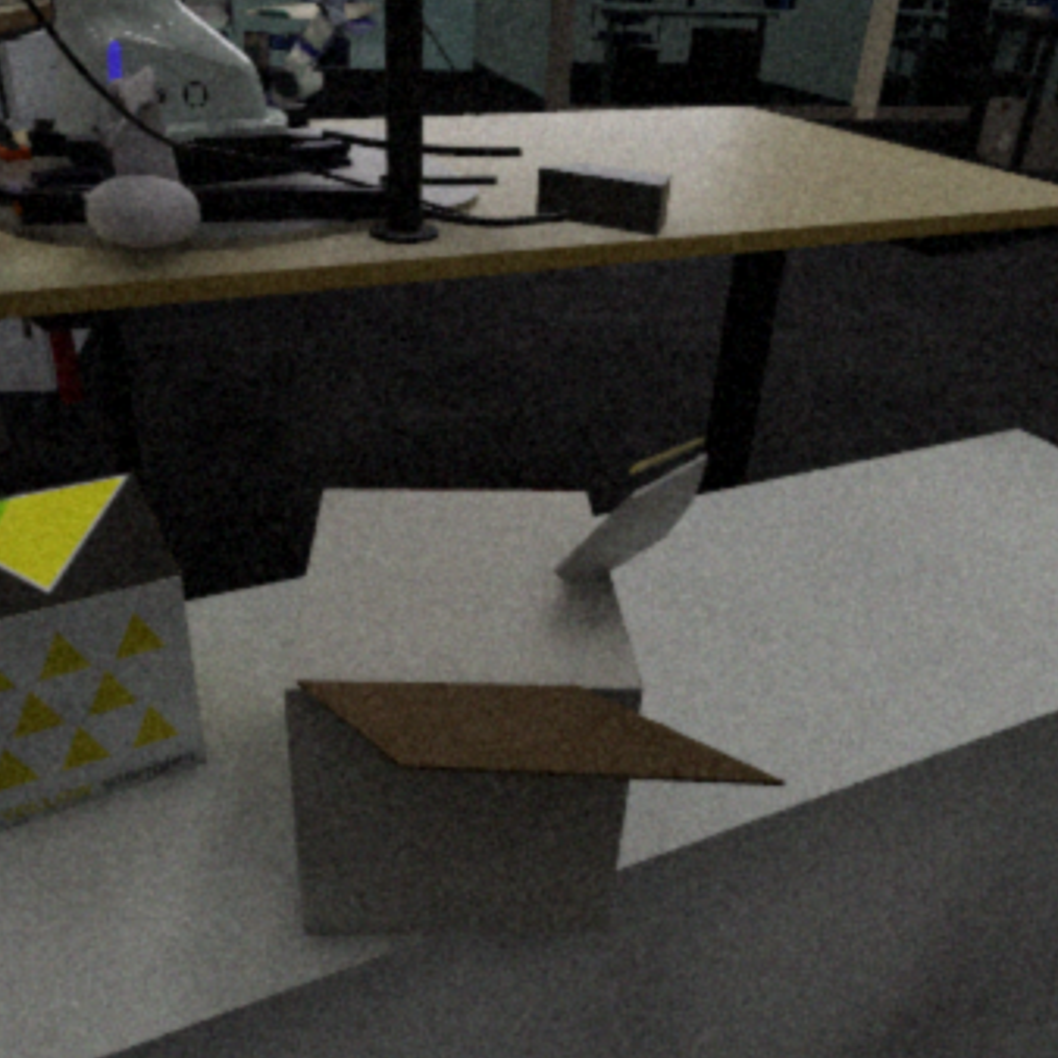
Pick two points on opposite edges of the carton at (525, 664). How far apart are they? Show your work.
Actual span ≈ 20.0 cm
Opposite edges: (510, 491), (550, 932)
Span in the image = √((550 - 510)² + (932 - 491)²) = 443 px
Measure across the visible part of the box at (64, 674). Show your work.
Actual span ≈ 16.4 cm
Opposite edges: (8, 494), (103, 797)
Span in the image = √((103 - 8)² + (797 - 494)²) = 318 px
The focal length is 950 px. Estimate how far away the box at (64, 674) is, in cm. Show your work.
Distance = focal length · actual span / span in the image = 950 · 16.4 / 318 = 49.0 cm
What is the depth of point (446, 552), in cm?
43.3
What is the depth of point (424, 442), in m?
2.219
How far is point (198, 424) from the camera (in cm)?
227.4
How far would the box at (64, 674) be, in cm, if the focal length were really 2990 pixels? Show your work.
Distance = focal length · actual span / span in the image = 2990 · 16.4 / 318 = 154.2 cm
